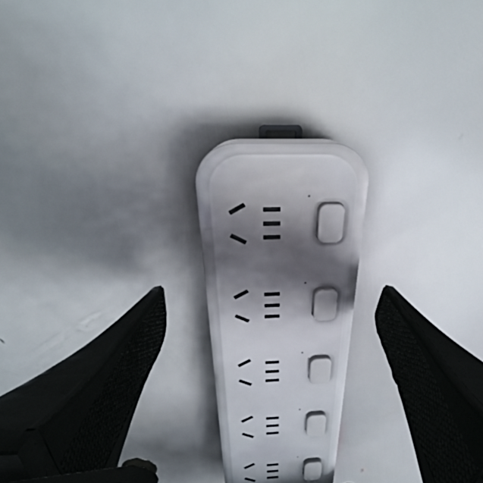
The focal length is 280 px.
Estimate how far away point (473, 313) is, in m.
0.177
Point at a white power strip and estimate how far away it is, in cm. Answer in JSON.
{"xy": [295, 217], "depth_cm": 11.7}
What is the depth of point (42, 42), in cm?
11.3
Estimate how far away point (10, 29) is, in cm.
11.0
